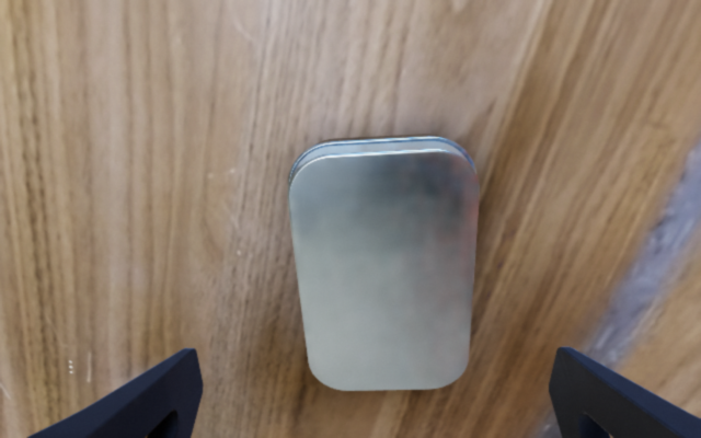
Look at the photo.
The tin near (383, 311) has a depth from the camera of 6.1 inches.
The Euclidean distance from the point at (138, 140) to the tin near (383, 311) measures 4.1 inches.
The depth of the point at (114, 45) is 5.5 inches.
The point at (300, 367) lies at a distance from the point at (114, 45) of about 5.7 inches.
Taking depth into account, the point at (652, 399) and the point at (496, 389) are 5.0 inches apart.
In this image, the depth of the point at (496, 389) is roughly 7.7 inches.
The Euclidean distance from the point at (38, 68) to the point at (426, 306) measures 6.0 inches.
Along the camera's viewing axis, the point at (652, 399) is 3.0 inches out.
